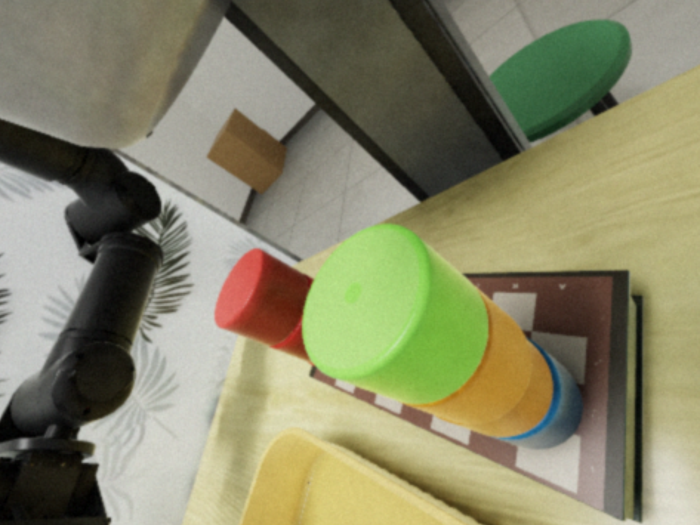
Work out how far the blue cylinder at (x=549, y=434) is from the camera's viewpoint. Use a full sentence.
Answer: The distance from the camera to the blue cylinder at (x=549, y=434) comes out to 6.1 in.
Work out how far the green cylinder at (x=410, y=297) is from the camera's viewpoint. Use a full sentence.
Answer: The distance from the camera to the green cylinder at (x=410, y=297) comes out to 3.3 in.
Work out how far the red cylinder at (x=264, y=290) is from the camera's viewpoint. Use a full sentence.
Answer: The distance from the camera to the red cylinder at (x=264, y=290) comes out to 6.5 in.
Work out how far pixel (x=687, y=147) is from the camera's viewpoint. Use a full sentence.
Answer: The distance from the camera to pixel (x=687, y=147) comes out to 9.2 in.
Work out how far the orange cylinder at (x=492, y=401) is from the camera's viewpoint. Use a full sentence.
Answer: The distance from the camera to the orange cylinder at (x=492, y=401) comes out to 4.5 in.
